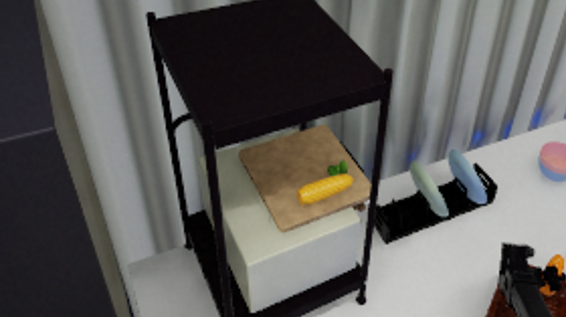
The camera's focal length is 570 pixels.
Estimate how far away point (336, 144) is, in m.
1.560
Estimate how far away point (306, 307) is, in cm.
143.2
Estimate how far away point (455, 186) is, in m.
1.942
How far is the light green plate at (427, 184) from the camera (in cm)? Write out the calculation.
Actual span ~ 18.6 cm
Opposite edges: (410, 163), (445, 216)
Span in the image = sqrt((445 - 410)**2 + (216 - 163)**2) = 64 px
Distance from the camera = focal length * actual span / span in the image = 570 * 18.6 / 64 = 165.7 cm
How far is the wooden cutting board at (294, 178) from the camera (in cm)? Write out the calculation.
Actual span ~ 26.7 cm
Opposite edges: (258, 193), (353, 156)
Span in the image = sqrt((353 - 258)**2 + (193 - 156)**2) = 102 px
Distance from the camera = focal length * actual span / span in the image = 570 * 26.7 / 102 = 149.2 cm
